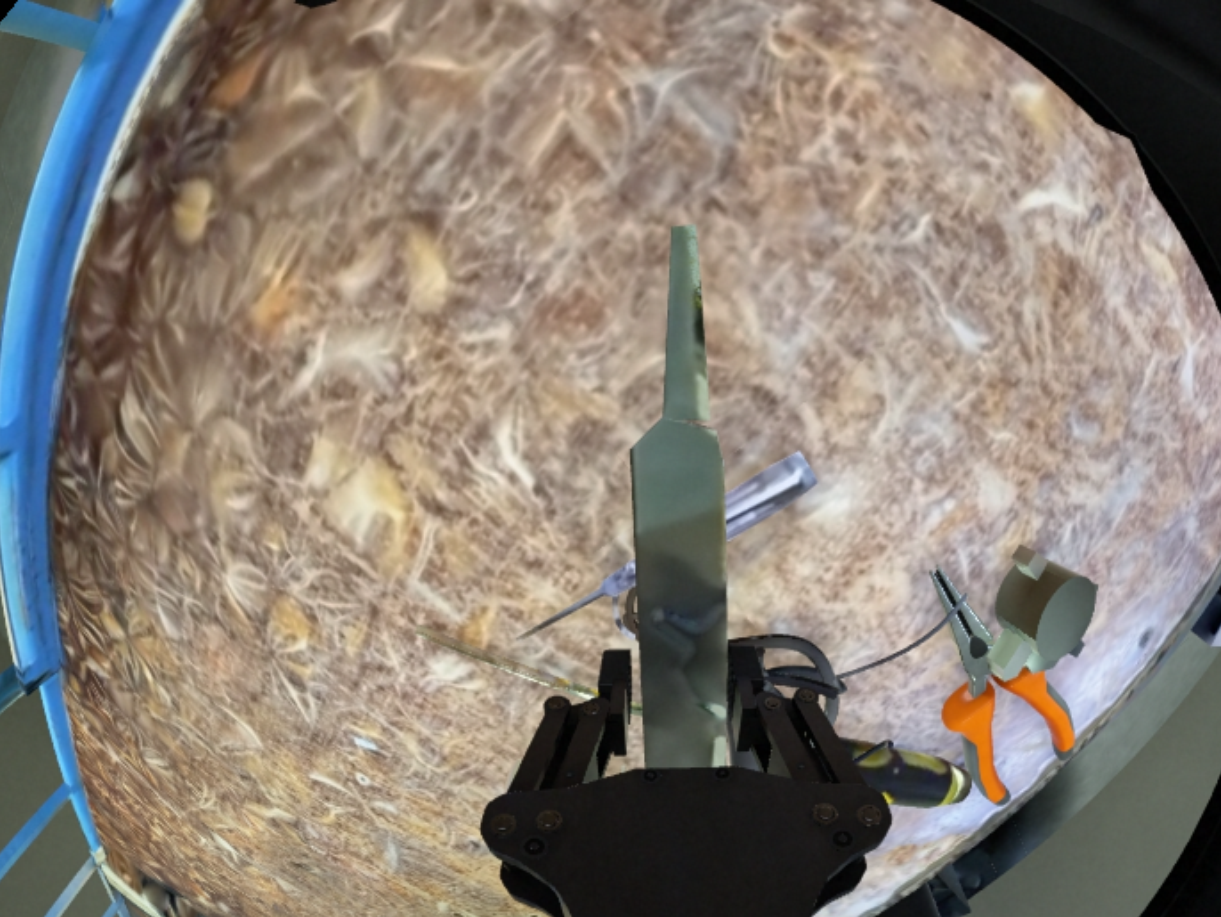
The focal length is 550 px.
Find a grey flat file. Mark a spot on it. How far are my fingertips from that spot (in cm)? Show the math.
Where the fingertips would meet: pixel (678, 662), depth ≈ 17.1 cm
Grey flat file: pixel (663, 522), depth ≈ 15.0 cm
Forward = object depth − fingertip depth = 15.0 − 17.1 = -2.1 cm
Right of the fingertips ≈ -0.6 cm
Down from the fingertips ≈ -4.5 cm
Straight-line distance = √(forward² + right² + down²) = √((-2.1)² + (-0.6)² + (-4.5)²) = 5.0 cm
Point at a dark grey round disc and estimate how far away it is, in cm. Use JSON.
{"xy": [1036, 622], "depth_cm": 16.8}
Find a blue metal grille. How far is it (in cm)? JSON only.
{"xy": [27, 609], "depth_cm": 20.5}
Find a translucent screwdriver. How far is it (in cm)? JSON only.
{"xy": [785, 490], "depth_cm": 17.4}
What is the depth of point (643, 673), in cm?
16.7
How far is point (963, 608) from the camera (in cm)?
18.5
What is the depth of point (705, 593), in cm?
15.5
